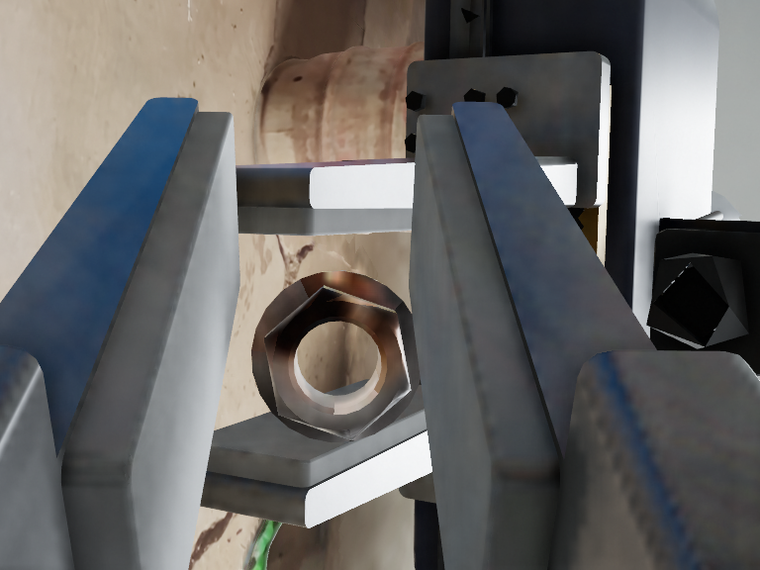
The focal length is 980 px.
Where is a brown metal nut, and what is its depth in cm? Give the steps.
Location: (284, 372)
Opposite edges: (323, 271), (344, 441)
Size in pixels = sqrt((344 - 323)^2 + (441 - 271)^2) = 171 px
Actual size ≈ 1.7 cm
Depth = focal length * actual size / size in pixels = 980 * 1.7 / 171 = 9.7 cm
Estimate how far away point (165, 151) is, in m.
0.074
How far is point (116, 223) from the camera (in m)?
0.063
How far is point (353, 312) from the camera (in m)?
0.090
